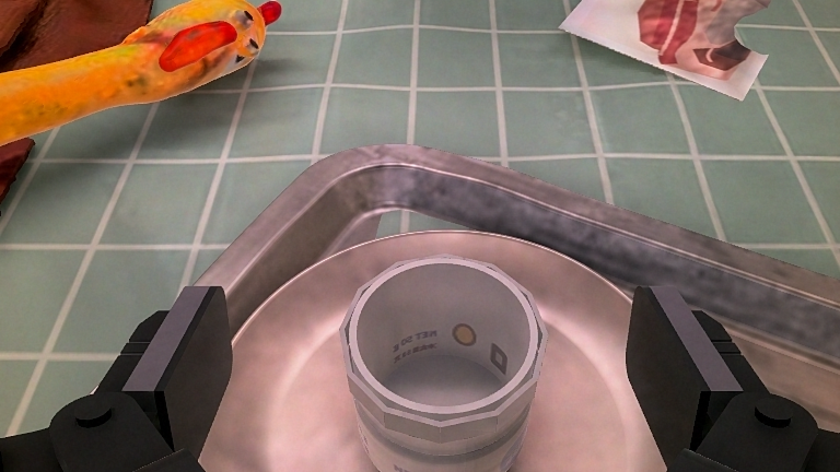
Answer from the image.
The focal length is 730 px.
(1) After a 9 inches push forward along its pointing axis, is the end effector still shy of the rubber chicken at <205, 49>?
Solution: No
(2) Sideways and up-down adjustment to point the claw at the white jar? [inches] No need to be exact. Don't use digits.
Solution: Left by zero inches / down by two inches
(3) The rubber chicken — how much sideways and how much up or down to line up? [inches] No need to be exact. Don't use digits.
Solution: Left by three inches / up by one inch
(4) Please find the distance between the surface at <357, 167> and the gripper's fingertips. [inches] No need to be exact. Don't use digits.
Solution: Five inches
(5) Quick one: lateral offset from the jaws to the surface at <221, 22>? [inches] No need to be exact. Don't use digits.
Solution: Left by three inches
